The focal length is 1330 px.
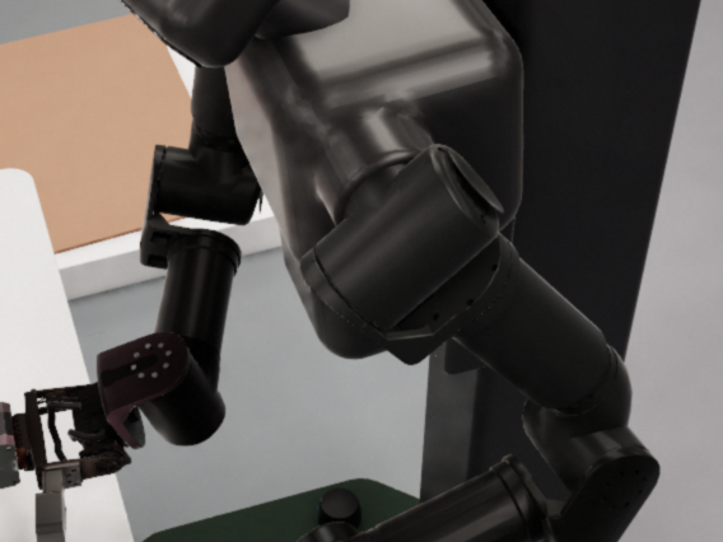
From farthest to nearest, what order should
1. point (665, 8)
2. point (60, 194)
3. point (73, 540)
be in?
point (60, 194) > point (73, 540) > point (665, 8)

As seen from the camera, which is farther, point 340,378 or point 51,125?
point 51,125

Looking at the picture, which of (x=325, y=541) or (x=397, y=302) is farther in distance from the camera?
(x=325, y=541)

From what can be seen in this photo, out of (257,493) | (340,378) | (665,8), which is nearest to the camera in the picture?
(665,8)

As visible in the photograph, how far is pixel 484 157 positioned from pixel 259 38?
21.3cm

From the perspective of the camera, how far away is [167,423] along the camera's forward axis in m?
1.375

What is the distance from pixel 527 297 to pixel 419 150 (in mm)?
145

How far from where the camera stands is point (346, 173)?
3.339 feet

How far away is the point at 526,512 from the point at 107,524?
508 millimetres

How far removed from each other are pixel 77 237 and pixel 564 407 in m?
1.864

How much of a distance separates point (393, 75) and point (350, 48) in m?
0.046

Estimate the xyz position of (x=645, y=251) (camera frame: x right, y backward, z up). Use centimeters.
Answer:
(29.0, -136.2, 2.0)

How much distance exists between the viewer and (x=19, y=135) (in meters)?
3.078

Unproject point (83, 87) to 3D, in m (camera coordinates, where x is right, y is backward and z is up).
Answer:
(-0.672, -3.218, 0.445)

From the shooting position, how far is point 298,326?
2778 millimetres

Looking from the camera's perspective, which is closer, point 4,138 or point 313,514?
point 313,514

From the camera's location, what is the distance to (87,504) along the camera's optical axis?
147.5 centimetres

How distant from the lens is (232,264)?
1.495m

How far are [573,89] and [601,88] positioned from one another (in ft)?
0.094

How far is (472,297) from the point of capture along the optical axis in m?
1.018

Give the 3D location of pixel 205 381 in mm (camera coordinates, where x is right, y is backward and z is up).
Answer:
(-162, -1386, -114)

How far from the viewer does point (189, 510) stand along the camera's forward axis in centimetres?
243.5

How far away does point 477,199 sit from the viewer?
39.80 inches
